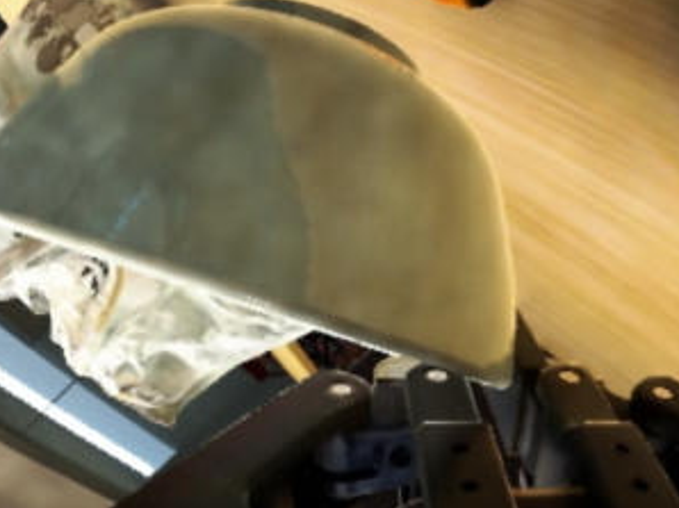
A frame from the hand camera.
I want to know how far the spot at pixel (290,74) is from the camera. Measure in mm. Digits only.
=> 107
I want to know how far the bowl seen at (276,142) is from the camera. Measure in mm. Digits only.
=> 99
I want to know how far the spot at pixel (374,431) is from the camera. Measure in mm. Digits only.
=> 119
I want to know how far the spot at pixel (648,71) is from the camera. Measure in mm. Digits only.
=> 174
